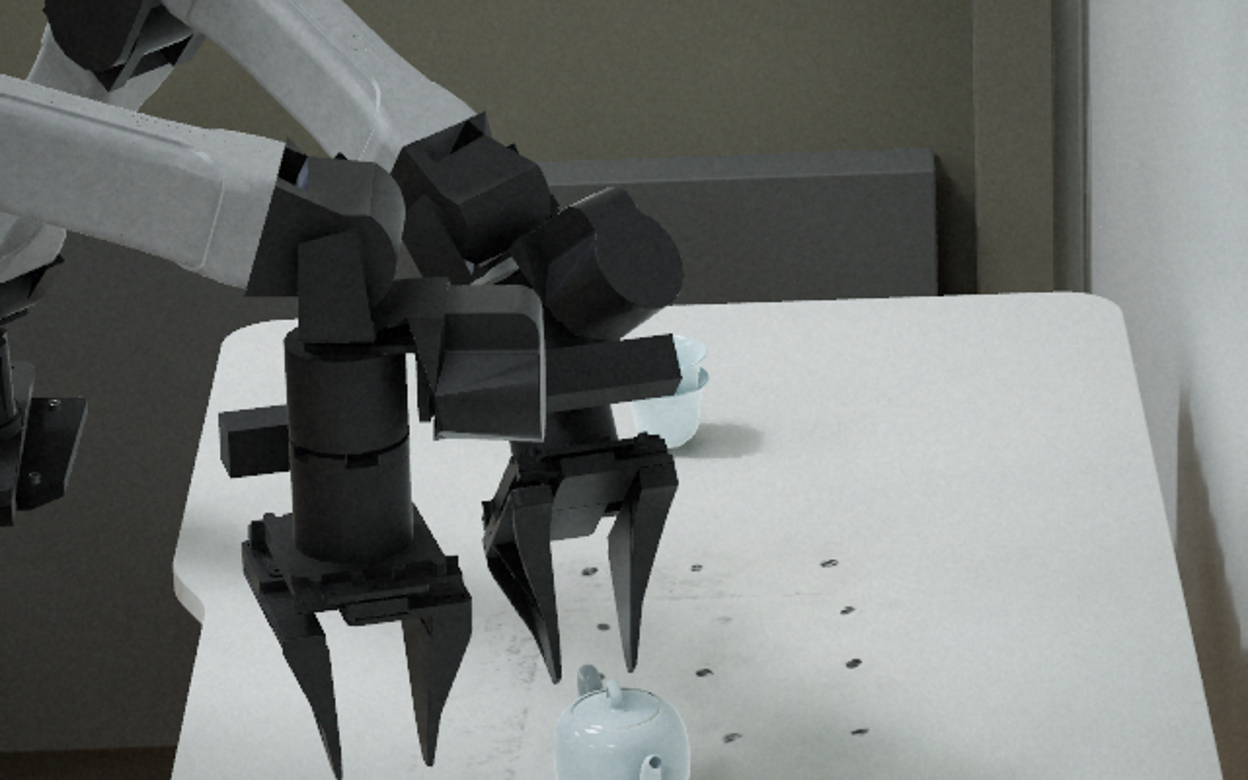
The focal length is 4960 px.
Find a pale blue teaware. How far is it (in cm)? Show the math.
Location: (642, 710)
Endpoints: (577, 704), (661, 704)
Apparent span = 661 - 577 = 84 px
Actual span ≈ 4.4 cm
Depth = focal length × actual span / apparent span = 4960 × 4.4 / 84 = 259.8 cm
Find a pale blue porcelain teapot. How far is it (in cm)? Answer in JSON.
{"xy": [626, 757], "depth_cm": 255.5}
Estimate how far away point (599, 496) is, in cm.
260.0
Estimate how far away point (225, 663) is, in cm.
282.5
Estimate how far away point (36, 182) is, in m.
2.271
